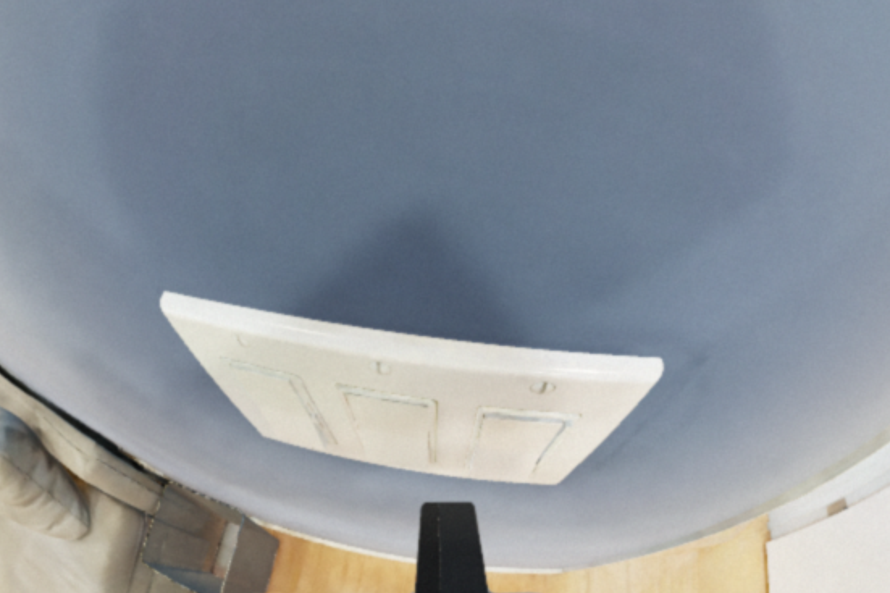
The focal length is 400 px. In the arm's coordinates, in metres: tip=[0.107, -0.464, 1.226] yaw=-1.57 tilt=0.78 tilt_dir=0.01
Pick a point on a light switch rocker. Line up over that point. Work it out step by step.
Light switch rocker: at (293, 420)
Going straight down, the gripper lands at: (439, 578)
Gap right in the image ~ -0.063 m
Gap up in the image ~ 0.051 m
Image right, in the arm's axes = (cos(yaw), sin(yaw)) = (cos(-1.57), sin(-1.57)) = (0.001, -1.000)
Image up, in the arm's axes = (-sin(yaw), cos(yaw)) = (1.000, 0.001)
Move = gap right * image right + gap up * image up = -0.063 * (0.001, -1.000) + 0.051 * (1.000, 0.001) = (0.051, 0.063) m
Target = tip + move = (0.107, -0.464) + (0.051, 0.063) = (0.158, -0.401) m
Length of the move = sqrt(0.051**2 + 0.063**2) = 0.081 m
Lined up to begin with (within 0.02 m)? 0.081 >= 0.02, so no
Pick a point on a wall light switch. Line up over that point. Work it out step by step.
Wall light switch: at (535, 380)
Going straight down, the gripper lands at: (439, 578)
Gap right in the image ~ 0.024 m
Gap up in the image ~ 0.040 m
Image right, in the arm's axes = (cos(yaw), sin(yaw)) = (cos(-1.57), sin(-1.57)) = (0.001, -1.000)
Image up, in the arm's axes = (-sin(yaw), cos(yaw)) = (1.000, 0.001)
Move = gap right * image right + gap up * image up = 0.024 * (0.001, -1.000) + 0.040 * (1.000, 0.001) = (0.040, -0.024) m
Target = tip + move = (0.107, -0.464) + (0.040, -0.024) = (0.147, -0.488) m
Length of the move = sqrt(0.040**2 + (-0.024)**2) = 0.047 m
Lined up to begin with (within 0.02 m)? 0.047 >= 0.02, so no
